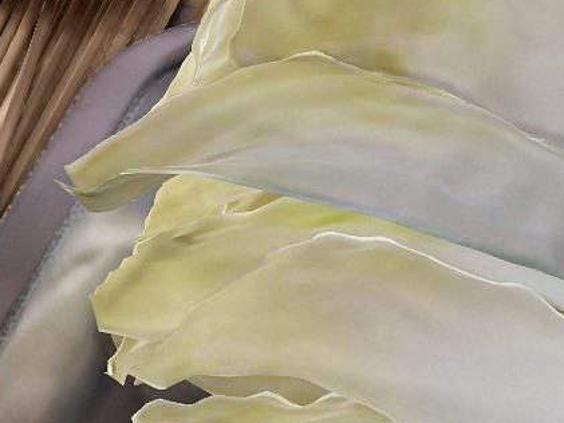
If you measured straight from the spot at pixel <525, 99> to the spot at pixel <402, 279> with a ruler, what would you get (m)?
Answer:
0.042 meters
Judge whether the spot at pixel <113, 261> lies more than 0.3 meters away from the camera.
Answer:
yes
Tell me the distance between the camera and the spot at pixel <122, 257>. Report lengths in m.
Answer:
0.557 meters
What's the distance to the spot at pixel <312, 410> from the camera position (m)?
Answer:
0.492 meters
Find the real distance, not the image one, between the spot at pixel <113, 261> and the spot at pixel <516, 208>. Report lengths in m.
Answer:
0.138 meters
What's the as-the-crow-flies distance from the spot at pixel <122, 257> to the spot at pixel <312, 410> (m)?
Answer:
0.077 meters
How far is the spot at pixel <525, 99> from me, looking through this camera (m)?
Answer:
0.449 meters
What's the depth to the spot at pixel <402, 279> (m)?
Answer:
0.476 meters
